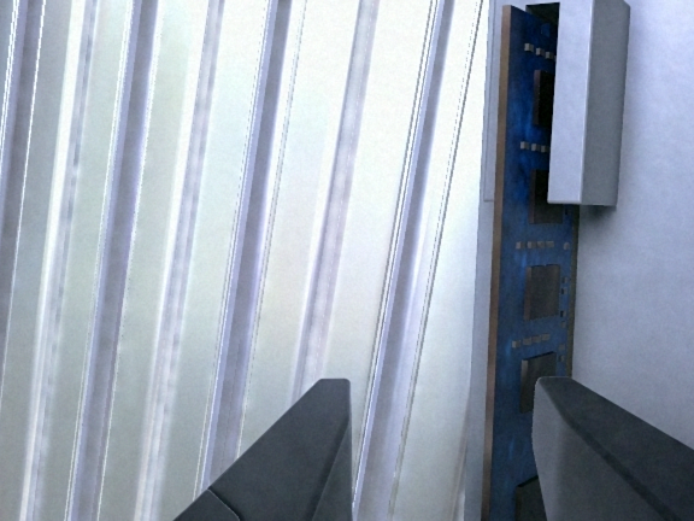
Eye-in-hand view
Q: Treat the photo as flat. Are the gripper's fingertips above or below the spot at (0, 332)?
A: below
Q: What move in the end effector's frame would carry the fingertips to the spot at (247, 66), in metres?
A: left by 0.036 m, up by 0.031 m and forward by 0.096 m
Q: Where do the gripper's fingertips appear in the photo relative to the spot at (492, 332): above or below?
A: below
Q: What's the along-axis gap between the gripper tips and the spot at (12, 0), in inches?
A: 5.4 in
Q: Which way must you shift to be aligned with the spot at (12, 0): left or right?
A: left
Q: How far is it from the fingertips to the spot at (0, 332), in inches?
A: 7.0 in
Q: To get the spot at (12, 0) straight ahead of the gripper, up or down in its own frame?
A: up
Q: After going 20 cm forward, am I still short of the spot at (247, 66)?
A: no
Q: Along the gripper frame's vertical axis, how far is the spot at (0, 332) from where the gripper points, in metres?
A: down by 0.050 m
